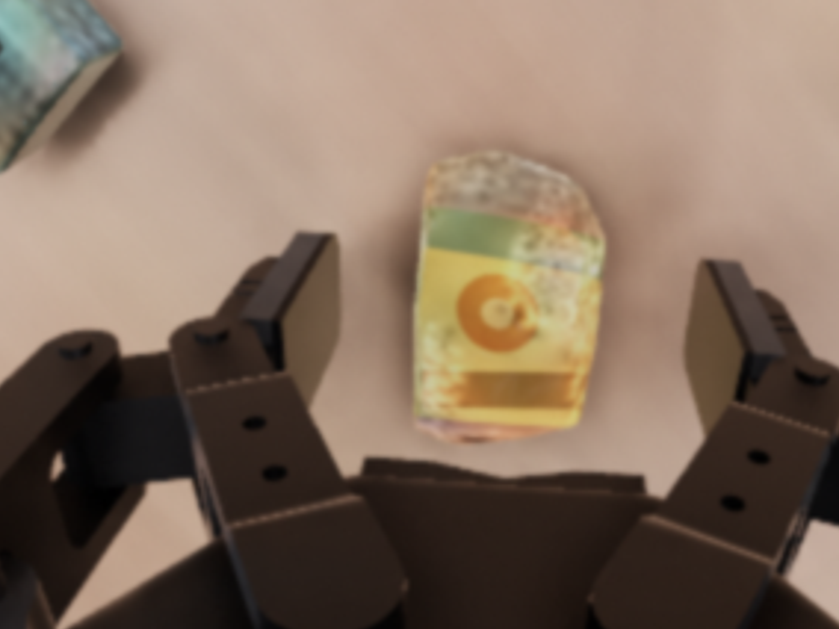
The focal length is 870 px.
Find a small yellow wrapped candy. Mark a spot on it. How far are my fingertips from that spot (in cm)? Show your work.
Where the fingertips would meet: pixel (515, 294), depth ≈ 15.7 cm
Small yellow wrapped candy: pixel (539, 249), depth ≈ 16.1 cm
Forward = object depth - fingertip depth = 16.1 - 15.7 = 0.4 cm
Right of the fingertips ≈ 0.4 cm
Down from the fingertips ≈ -0.9 cm
Straight-line distance = √(forward² + right² + down²) = √(0.4² + 0.4² + (-0.9)²) = 1.1 cm
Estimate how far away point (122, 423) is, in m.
0.108
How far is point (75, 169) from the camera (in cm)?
16.5
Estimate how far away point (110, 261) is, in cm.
17.6
